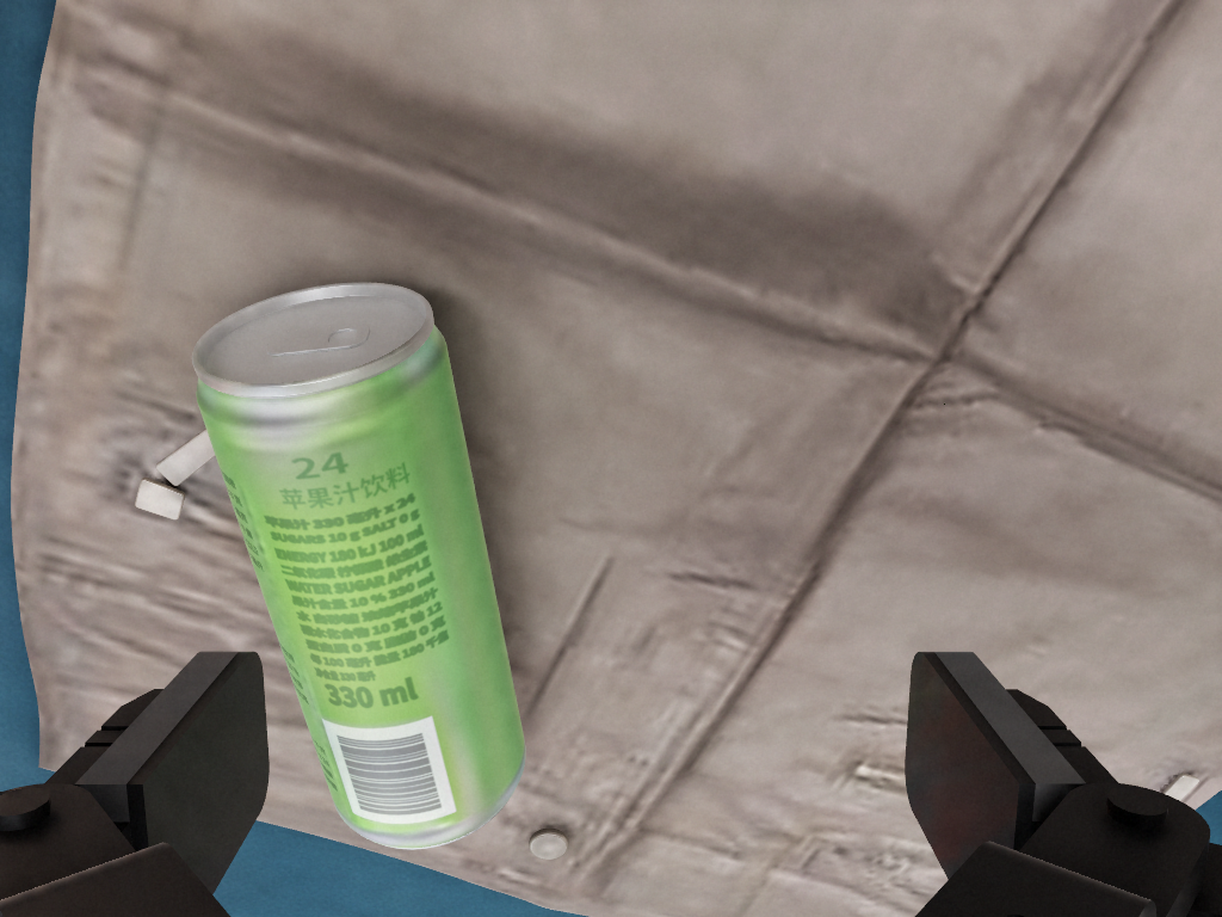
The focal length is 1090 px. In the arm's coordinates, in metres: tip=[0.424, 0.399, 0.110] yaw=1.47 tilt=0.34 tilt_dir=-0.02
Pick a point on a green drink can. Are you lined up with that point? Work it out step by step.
Green drink can: pixel (403, 770)
Going straight down, the gripper lands at: (579, 291)
Error right in the image ≈ -0.046 m
Error up in the image ≈ -0.108 m
Image right, in the arm's axes = (cos(yaw), sin(yaw)) = (cos(1.47), sin(1.47)) = (0.101, 0.995)
Image up, in the arm's axes = (-sin(yaw), cos(yaw)) = (-0.995, 0.101)
Move = error right * image right + error up * image up = -0.046 * (0.101, 0.995) + (-0.108) * (-0.995, 0.101) = (0.103, -0.057) m
Goal = tip + move = (0.424, 0.399) + (0.103, -0.057) = (0.527, 0.342) m
Distance to move = sqrt(0.103^2 + (-0.057)^2) = 0.118 m
Lined up (within 0.02 m)? 0.118 >= 0.02, so no
